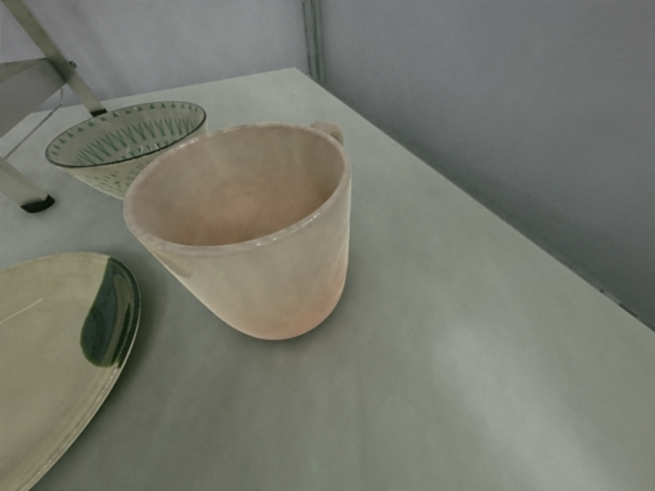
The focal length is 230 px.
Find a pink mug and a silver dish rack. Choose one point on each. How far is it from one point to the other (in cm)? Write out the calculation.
Pink mug: pixel (250, 189), depth ~ 14.5 cm
Silver dish rack: pixel (24, 80), depth ~ 27.7 cm
Offset across the image ~ 35.4 cm
Depth offset = 27.7 - 14.5 = 13.2 cm
Distance = sqrt(offset across the image**2 + depth offset**2) = sqrt(35.4**2 + 13.2**2) = 37.8 cm
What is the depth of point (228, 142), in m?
0.121
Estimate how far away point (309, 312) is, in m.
0.111
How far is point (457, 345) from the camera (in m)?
0.129
